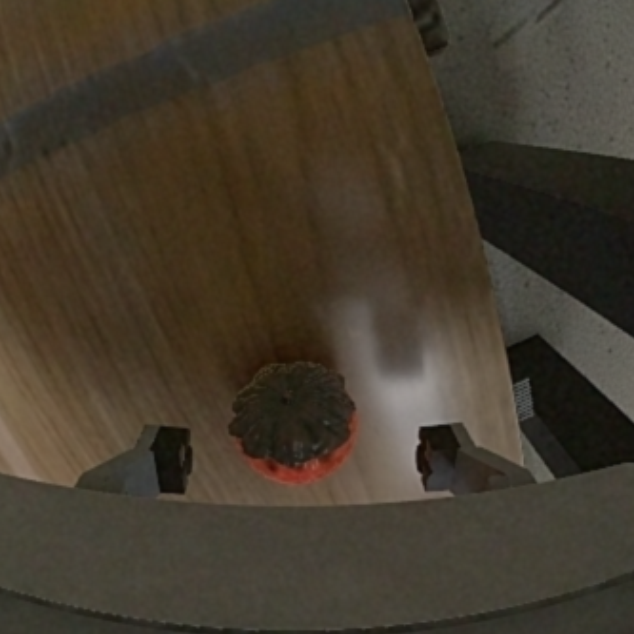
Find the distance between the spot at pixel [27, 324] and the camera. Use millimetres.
174

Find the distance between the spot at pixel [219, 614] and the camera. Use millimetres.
83

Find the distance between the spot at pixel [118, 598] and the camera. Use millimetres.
83

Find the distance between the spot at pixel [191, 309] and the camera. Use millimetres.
174

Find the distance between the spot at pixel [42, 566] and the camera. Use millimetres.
86

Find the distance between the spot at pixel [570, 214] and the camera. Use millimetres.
513

